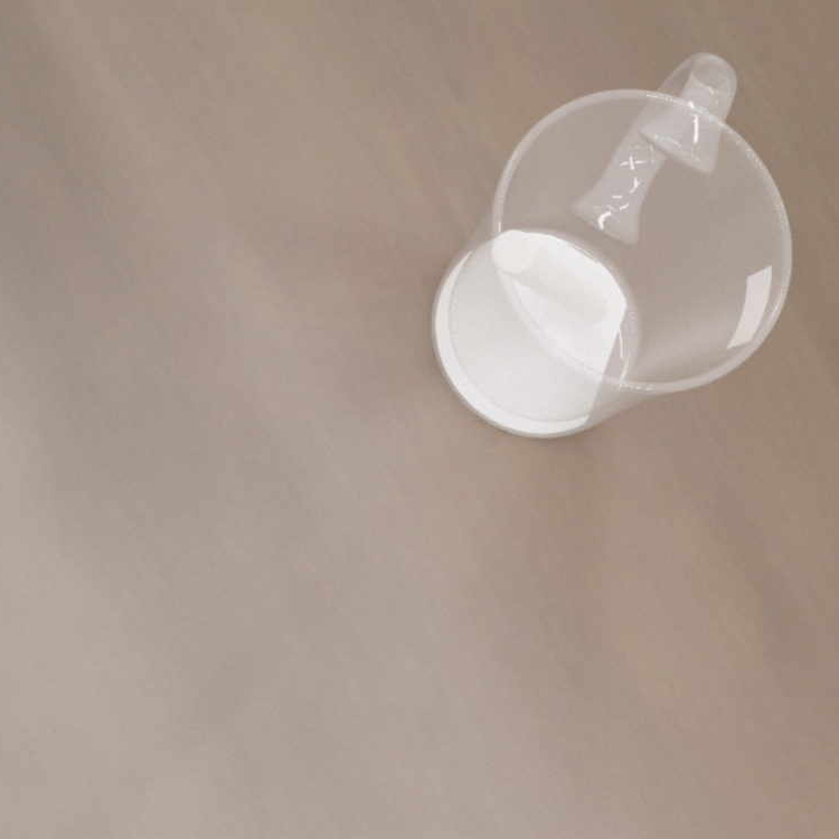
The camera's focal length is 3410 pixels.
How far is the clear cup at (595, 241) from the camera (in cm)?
90.6
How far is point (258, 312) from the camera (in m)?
0.98
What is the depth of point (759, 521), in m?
1.00
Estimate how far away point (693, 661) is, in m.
0.99
